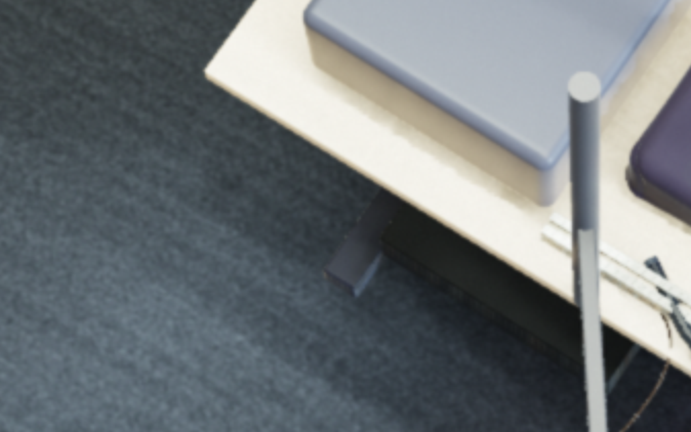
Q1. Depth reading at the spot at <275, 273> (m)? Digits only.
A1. 5.61

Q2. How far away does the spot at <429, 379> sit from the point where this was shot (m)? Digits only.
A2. 5.53

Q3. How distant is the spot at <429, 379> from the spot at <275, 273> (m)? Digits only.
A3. 0.33

